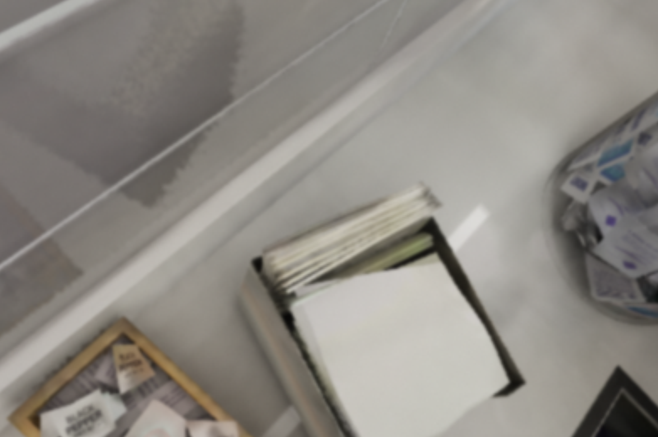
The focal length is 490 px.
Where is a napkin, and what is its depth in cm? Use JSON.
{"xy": [421, 323], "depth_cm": 34.5}
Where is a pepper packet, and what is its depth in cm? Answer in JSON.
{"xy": [74, 426], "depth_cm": 30.8}
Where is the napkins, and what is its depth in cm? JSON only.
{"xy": [332, 256], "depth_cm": 32.4}
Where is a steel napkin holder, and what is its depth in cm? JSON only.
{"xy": [320, 415], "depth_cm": 33.5}
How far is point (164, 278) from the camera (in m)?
0.359
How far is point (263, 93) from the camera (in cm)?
26.2
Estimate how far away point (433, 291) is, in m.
0.355
